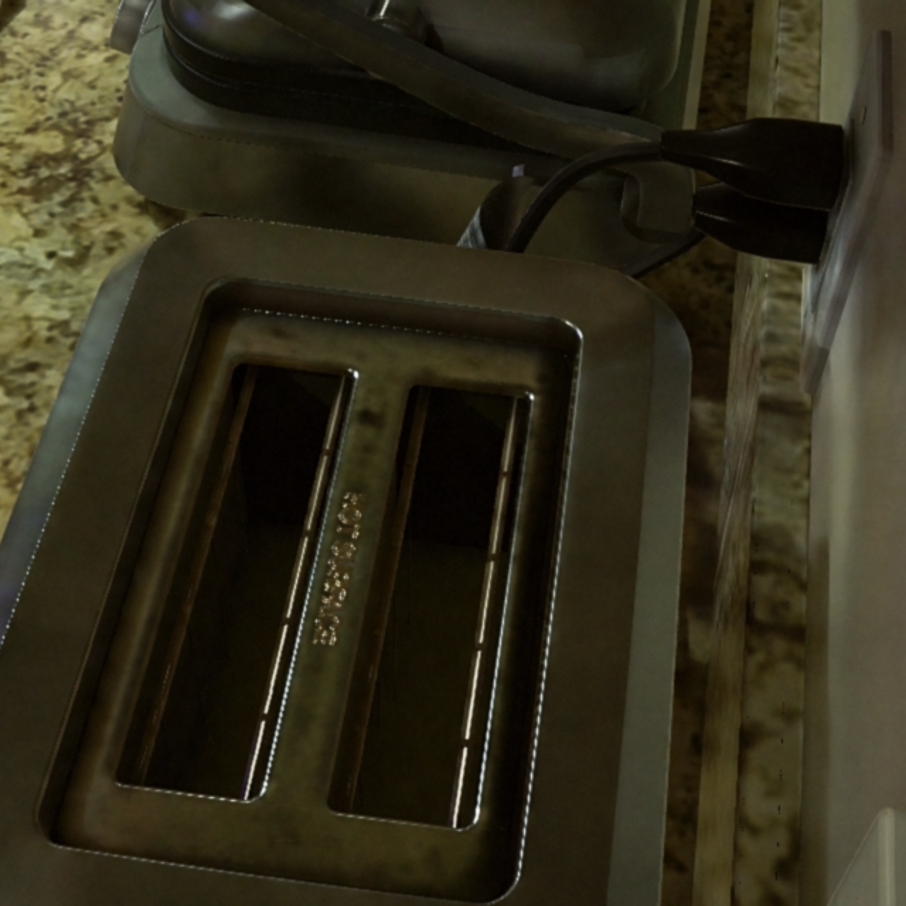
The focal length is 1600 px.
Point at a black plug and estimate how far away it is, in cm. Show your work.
Pixel: (794, 163)
Edges: (659, 144), (843, 168)
Span in pixels = sqrt((843 - 659)^2 + (168 - 144)^2) = 186 px
Physical span ≈ 6.3 cm
Depth = focal length * physical span / span in pixels = 1600 * 6.3 / 186 = 54.2 cm
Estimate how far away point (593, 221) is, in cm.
73.6
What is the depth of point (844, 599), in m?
0.48
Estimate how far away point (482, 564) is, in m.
0.57
